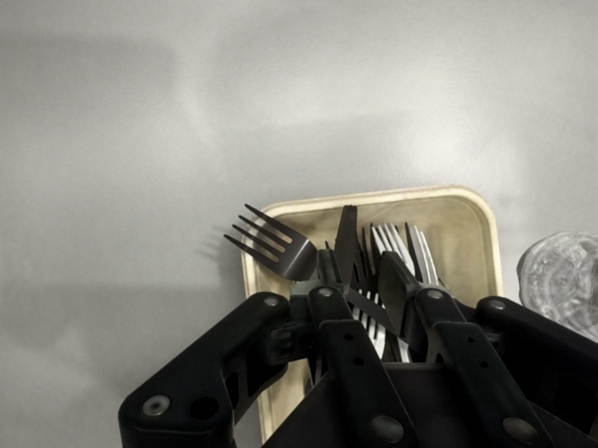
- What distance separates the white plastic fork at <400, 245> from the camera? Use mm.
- Approximately 245 mm
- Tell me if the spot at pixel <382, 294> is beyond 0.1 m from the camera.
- Yes
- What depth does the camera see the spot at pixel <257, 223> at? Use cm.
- Approximately 21 cm
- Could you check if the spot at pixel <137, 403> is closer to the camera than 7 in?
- Yes
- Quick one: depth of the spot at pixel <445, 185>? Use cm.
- Approximately 22 cm
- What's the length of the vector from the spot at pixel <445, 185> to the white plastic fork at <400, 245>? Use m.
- Approximately 0.05 m
